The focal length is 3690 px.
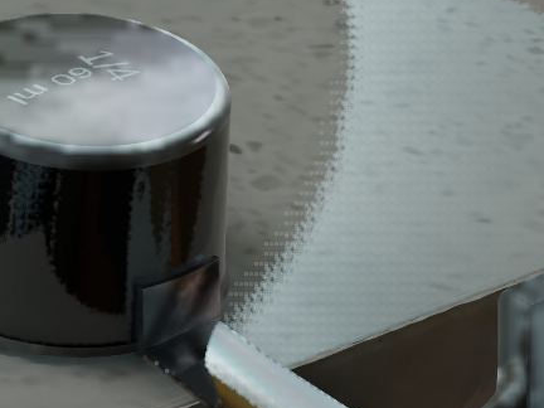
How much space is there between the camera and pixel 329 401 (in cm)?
56.1

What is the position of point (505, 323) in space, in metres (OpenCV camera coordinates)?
(0.032, 0.016, 0.511)

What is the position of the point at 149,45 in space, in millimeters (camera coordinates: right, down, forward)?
(-19, -25, 580)

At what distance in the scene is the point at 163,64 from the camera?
1.886 ft

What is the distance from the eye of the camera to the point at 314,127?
636 mm

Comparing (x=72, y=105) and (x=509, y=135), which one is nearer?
(x=72, y=105)

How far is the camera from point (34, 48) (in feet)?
1.890

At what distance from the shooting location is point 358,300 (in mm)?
589

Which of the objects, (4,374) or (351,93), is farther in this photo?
(351,93)

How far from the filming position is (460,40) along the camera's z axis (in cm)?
67.0

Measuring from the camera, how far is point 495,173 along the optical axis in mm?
629

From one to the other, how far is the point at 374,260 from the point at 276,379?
44mm

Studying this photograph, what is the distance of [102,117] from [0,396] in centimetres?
4.5

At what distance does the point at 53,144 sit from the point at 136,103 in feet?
0.060

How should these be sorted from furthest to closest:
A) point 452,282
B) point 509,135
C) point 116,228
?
point 509,135
point 452,282
point 116,228

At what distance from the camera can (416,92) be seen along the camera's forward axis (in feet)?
2.136

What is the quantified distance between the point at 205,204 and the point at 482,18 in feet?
0.417
